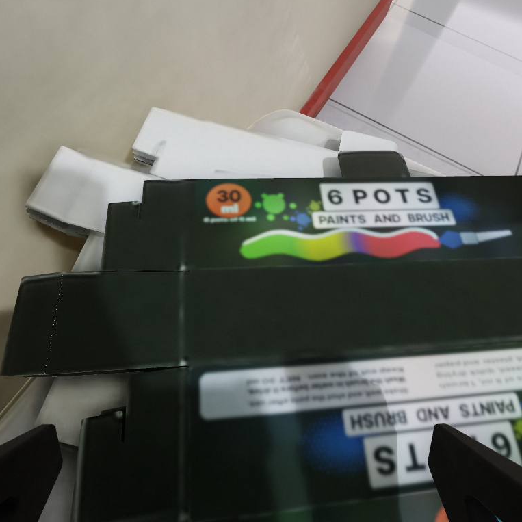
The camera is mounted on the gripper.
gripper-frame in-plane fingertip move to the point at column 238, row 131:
left by 0.7 cm, up by 8.8 cm
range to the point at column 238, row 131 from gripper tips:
13.3 cm
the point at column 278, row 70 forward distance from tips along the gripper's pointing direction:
33.4 cm
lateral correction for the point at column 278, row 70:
right by 2.5 cm
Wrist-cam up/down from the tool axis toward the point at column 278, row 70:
up
